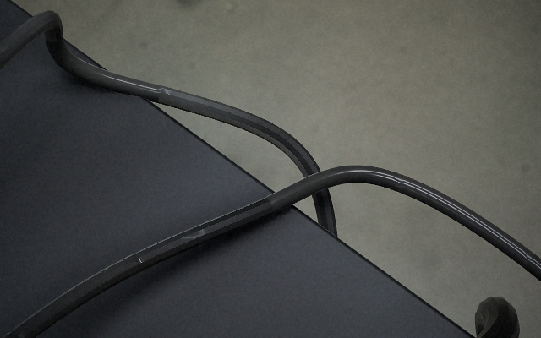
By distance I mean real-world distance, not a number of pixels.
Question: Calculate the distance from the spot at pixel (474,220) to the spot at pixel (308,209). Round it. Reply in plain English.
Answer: I'd say 0.9 m.

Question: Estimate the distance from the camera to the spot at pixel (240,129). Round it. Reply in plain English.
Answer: Estimated at 1.5 m.

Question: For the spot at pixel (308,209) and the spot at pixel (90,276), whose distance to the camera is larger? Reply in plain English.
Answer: The spot at pixel (308,209), I'd say.

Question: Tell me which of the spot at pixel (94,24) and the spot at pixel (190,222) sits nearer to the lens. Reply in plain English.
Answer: The spot at pixel (190,222), by the look of it.

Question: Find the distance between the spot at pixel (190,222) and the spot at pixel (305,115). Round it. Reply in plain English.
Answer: Approximately 1.0 m.

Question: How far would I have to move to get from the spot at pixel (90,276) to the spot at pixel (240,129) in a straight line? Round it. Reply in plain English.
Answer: 1.0 m

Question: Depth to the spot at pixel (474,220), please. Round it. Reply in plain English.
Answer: About 0.5 m from the camera.

